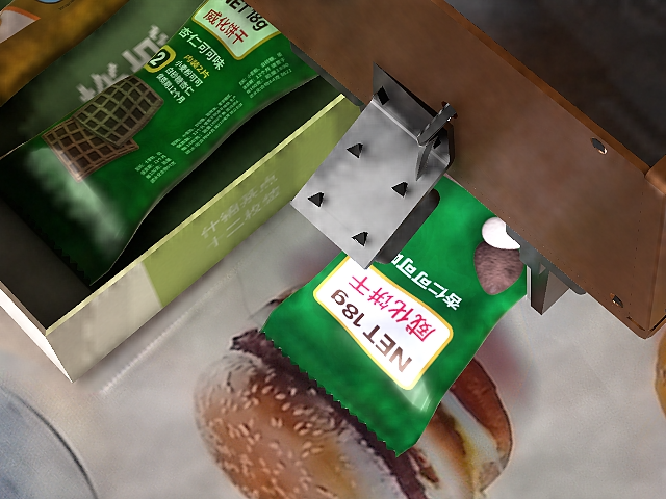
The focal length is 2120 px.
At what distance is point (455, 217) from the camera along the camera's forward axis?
61.5 centimetres

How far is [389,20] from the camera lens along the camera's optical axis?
495 millimetres

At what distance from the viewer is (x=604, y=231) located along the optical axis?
48.6 cm

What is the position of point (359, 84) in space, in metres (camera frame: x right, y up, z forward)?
(0.007, 0.042, 0.544)

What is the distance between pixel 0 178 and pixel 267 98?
3.73 inches

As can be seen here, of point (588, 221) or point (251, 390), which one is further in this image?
point (251, 390)

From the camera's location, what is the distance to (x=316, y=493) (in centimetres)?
67.0

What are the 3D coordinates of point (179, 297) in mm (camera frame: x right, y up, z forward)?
(-51, -16, 703)

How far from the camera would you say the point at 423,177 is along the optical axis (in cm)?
52.9

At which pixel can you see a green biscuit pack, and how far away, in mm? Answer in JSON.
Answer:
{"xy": [78, 161], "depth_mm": 707}

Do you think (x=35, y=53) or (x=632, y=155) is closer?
(x=632, y=155)

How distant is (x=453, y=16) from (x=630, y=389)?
23.9 cm

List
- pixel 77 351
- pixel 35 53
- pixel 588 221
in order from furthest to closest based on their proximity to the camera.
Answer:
pixel 35 53 → pixel 77 351 → pixel 588 221

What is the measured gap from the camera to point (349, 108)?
2.273 ft

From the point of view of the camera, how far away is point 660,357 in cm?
67.7

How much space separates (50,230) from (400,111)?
0.692ft

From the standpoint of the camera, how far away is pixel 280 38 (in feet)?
2.355

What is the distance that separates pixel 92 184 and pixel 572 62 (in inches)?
11.06
